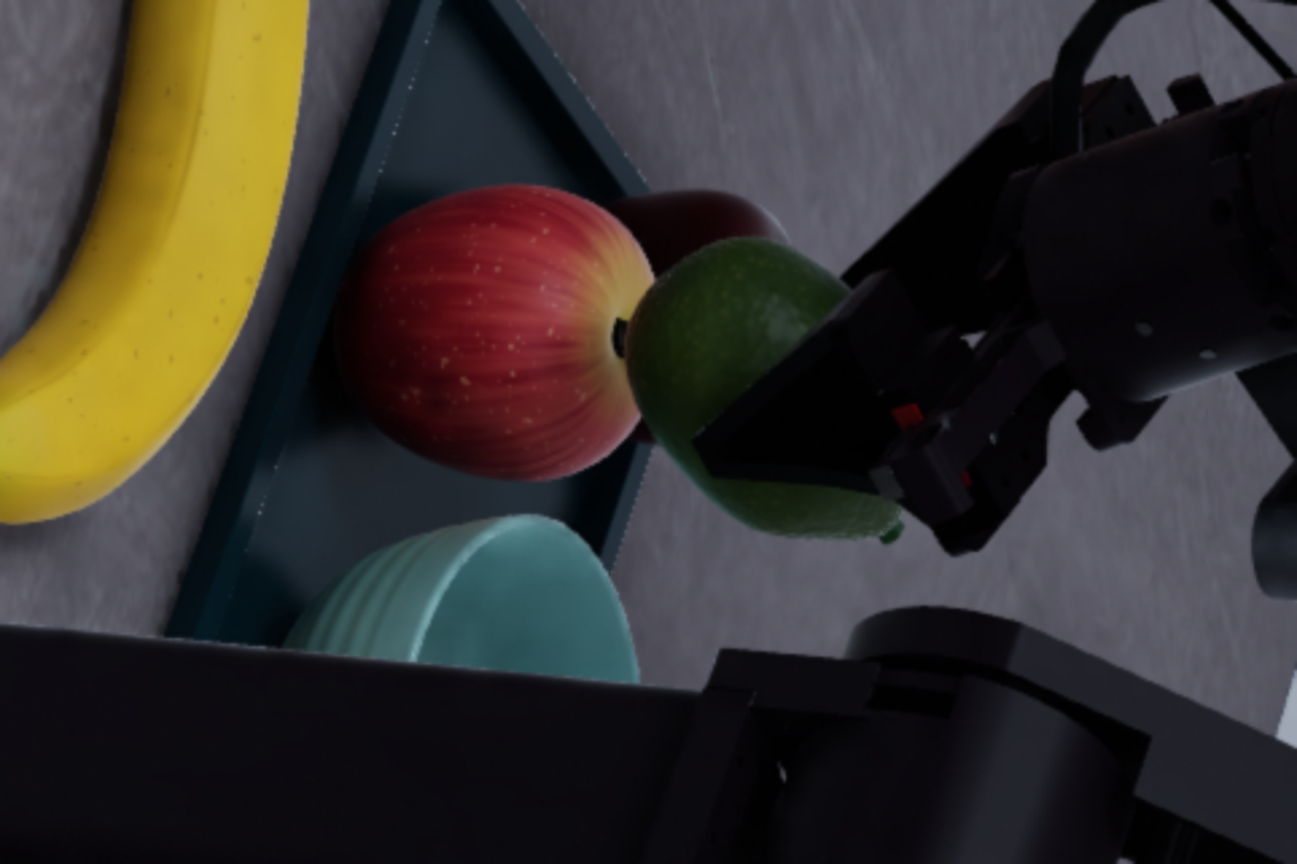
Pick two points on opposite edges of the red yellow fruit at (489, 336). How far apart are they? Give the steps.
True size ≈ 6.8 cm
Edge pixels: (476, 476), (505, 186)
Size in pixels = sqrt((505 - 476)^2 + (476 - 186)^2) = 291 px
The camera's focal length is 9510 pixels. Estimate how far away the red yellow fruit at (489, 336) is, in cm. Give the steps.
Distance = focal length * true size / size in pixels = 9510 * 6.8 / 291 = 222.2 cm
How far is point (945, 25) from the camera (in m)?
2.514
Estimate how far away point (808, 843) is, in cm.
165.6
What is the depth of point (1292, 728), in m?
2.722
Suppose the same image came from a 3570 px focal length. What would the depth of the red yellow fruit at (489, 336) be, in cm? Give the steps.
Distance = focal length * true size / size in pixels = 3570 * 6.8 / 291 = 83.4 cm
